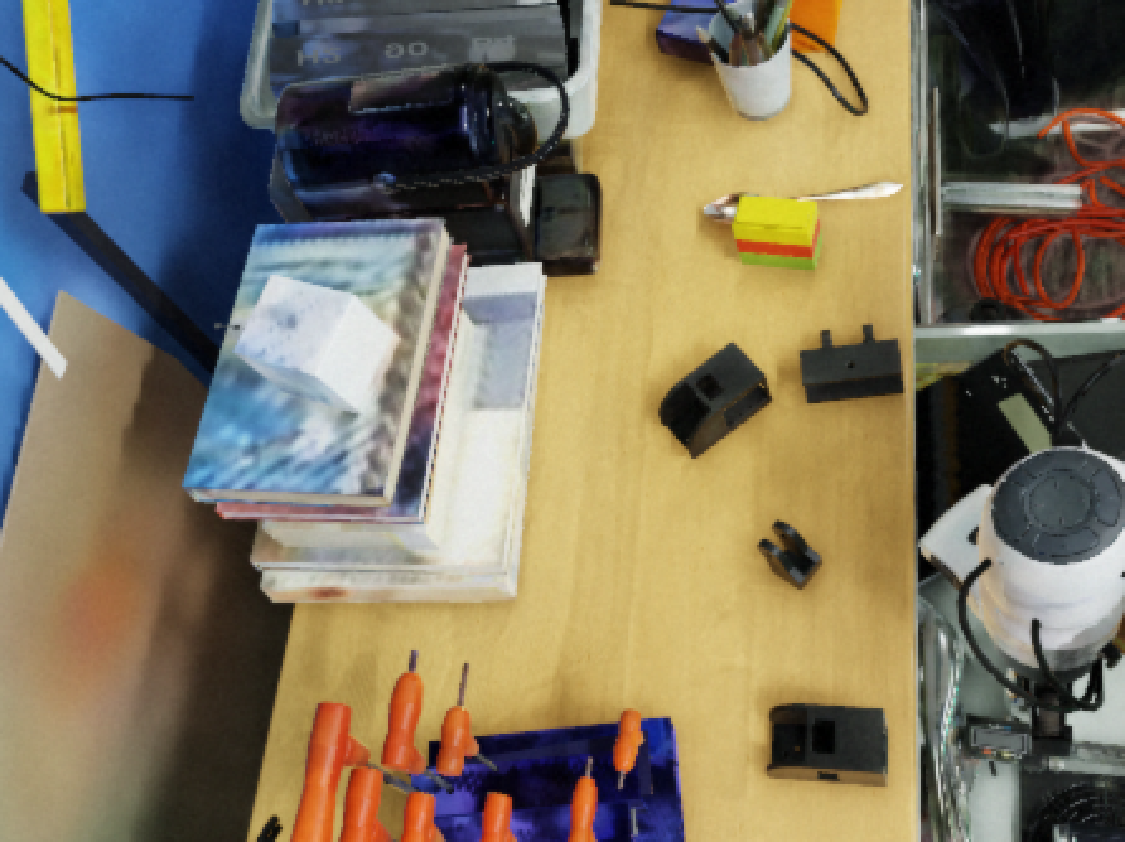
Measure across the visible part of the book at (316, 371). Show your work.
Actual size ≈ 24.2 cm
Edge pixels: (285, 504), (353, 221)
Apparent size = √((353 − 285)² + (504 − 221)²) = 291 px
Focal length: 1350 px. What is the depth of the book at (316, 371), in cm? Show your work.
Depth = focal length × actual size / apparent size = 1350 × 24.2 / 291 = 112.3 cm
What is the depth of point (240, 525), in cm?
159.1
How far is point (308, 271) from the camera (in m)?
1.094
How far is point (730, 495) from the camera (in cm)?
108.0
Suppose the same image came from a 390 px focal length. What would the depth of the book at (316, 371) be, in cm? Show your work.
Depth = focal length × actual size / apparent size = 390 × 24.2 / 291 = 32.4 cm
